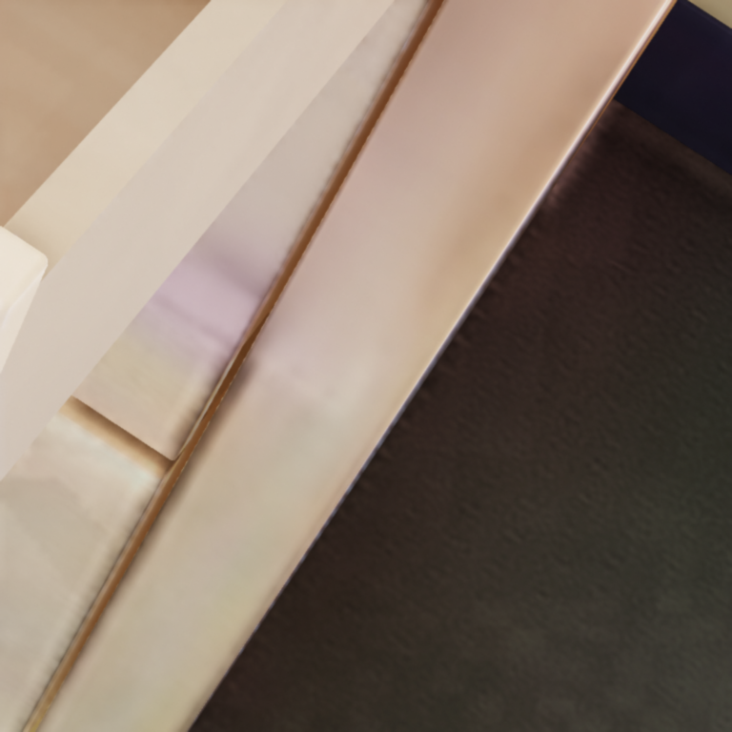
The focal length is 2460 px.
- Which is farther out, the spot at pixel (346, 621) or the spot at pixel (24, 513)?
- the spot at pixel (346, 621)
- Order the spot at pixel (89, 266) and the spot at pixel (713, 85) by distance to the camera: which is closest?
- the spot at pixel (89, 266)
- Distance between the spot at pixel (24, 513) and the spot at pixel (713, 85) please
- about 0.76 metres
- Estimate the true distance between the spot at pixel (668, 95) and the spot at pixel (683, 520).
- about 0.30 metres
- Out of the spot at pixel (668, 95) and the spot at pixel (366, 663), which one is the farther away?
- the spot at pixel (668, 95)
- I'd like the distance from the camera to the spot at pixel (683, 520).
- about 1.35 metres
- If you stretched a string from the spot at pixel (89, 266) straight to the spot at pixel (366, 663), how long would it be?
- about 0.82 metres
